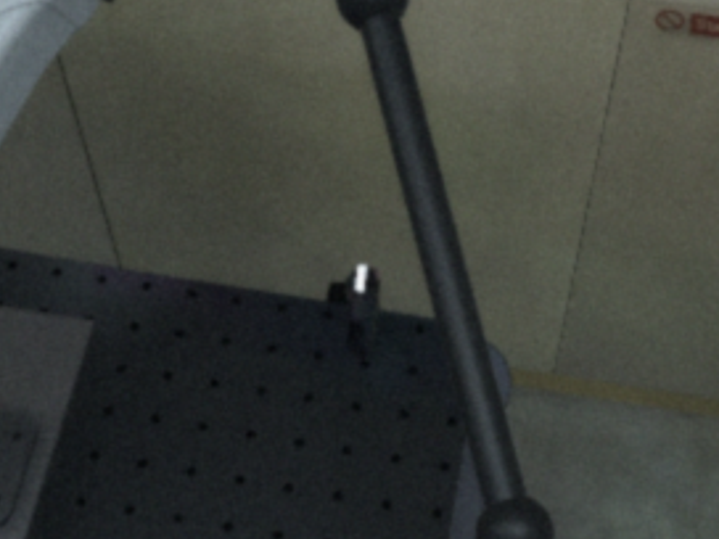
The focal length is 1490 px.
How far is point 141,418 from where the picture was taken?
35.99 inches

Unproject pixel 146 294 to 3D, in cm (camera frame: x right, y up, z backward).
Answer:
(-13.7, -1.6, -96.1)

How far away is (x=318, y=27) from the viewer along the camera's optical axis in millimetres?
1202

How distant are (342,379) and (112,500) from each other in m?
0.158

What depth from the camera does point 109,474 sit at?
895mm

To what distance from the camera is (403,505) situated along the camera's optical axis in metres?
0.881

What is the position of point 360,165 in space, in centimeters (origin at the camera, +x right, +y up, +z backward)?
(0.2, 9.5, -135.3)

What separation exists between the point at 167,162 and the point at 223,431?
21.55 inches

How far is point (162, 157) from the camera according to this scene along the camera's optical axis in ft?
4.602

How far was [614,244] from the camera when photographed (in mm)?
1385

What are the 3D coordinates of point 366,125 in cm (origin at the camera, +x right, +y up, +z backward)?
(0.6, 12.6, -130.1)

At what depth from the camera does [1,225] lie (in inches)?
61.76

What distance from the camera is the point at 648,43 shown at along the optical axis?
1143mm

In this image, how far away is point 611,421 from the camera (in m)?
1.760

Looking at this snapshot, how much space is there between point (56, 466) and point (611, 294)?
72.2cm
